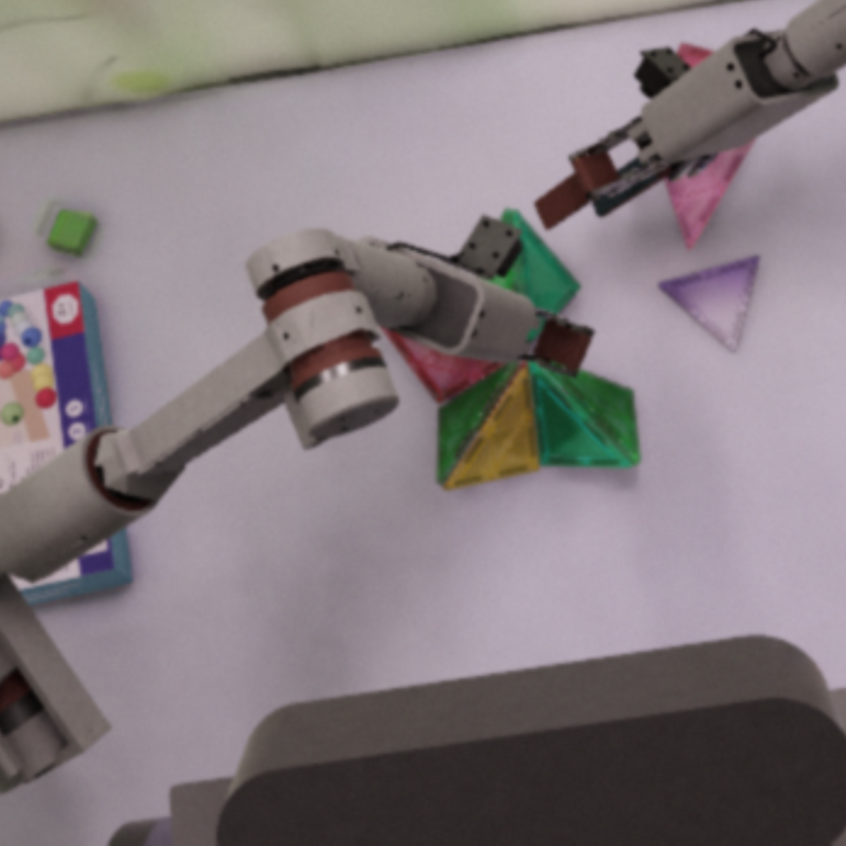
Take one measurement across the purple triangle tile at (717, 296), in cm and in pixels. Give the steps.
Actual size ≈ 6.1 cm
Opposite edges: (662, 282), (748, 304)
Size in the image = √((748 − 662)² + (304 − 282)²) = 89 px
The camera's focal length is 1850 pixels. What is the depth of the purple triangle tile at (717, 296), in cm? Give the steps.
Distance = focal length × actual size / size in the image = 1850 × 6.1 / 89 = 126.8 cm
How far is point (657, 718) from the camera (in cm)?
43.6
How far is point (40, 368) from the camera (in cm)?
132.0
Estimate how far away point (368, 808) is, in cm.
44.8
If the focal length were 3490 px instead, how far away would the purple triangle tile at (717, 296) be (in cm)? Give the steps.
Distance = focal length × actual size / size in the image = 3490 × 6.1 / 89 = 239.2 cm
